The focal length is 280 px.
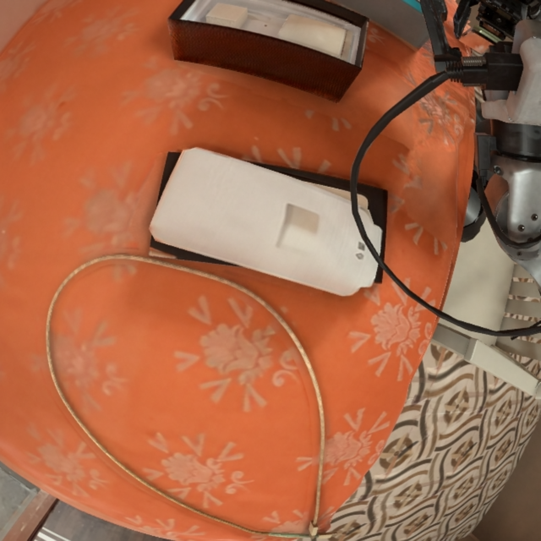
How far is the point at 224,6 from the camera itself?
187 mm

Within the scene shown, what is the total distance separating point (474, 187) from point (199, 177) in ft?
1.506

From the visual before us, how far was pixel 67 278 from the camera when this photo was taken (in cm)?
20.5

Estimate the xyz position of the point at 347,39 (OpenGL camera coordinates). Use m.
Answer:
(0.079, 0.236, -0.207)

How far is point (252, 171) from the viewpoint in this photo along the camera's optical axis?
0.218 meters

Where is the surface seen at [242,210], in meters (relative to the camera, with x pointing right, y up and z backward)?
(-0.022, 0.047, -0.213)

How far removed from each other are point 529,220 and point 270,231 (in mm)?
187

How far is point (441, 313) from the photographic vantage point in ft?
0.544

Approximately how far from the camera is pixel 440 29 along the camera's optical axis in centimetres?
9.6

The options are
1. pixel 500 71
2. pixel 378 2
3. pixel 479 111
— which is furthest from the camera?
pixel 479 111

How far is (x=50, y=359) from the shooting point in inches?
7.87

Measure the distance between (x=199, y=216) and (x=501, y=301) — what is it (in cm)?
93.3

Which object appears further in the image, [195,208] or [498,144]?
[195,208]

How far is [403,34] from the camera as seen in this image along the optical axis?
25.6 centimetres

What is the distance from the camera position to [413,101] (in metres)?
0.098

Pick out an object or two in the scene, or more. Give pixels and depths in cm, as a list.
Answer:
- open phone box (327, 82): 22.1 cm
- white phone packaging (194, 210): 20.7 cm
- thin beige cable (237, 286): 22.9 cm

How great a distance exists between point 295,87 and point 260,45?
63 millimetres

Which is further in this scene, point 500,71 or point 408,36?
point 408,36
